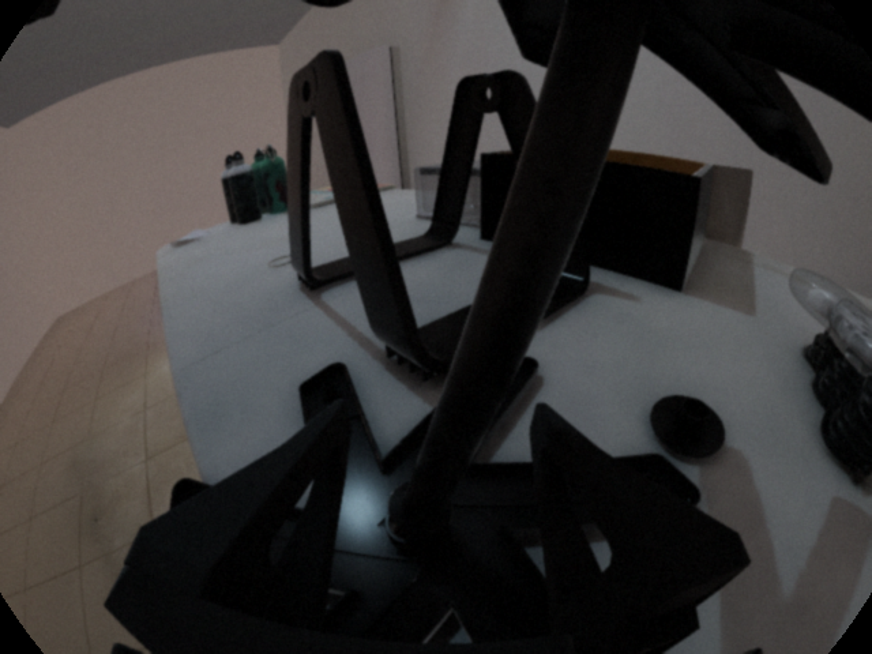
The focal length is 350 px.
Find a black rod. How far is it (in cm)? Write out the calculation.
Pixel: (506, 293)
Opposite edges: (488, 256), (558, 281)
Span in the image = √((558 − 488)² + (281 − 256)²) = 74 px
Physical span ≈ 1.5 cm
Distance from the camera = focal length × physical span / span in the image = 350 × 1.5 / 74 = 7.1 cm
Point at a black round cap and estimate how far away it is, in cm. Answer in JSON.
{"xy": [684, 424], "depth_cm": 15.5}
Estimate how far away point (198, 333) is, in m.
0.314
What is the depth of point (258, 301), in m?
0.366
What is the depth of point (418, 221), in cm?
61.4
